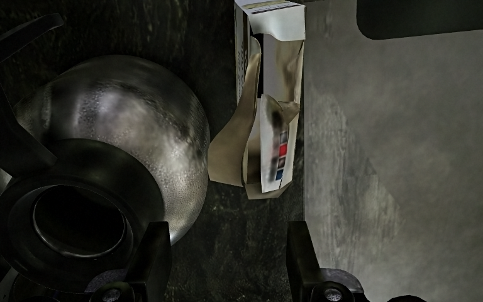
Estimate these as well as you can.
- the food package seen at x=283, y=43 approach depth from the jaw tips: 11.3 centimetres
- left/right shift for pixel x=5, y=228: left 13.8 centimetres
- lateral and vertical TCP move to the food package: right 3.2 centimetres / up 7.0 centimetres
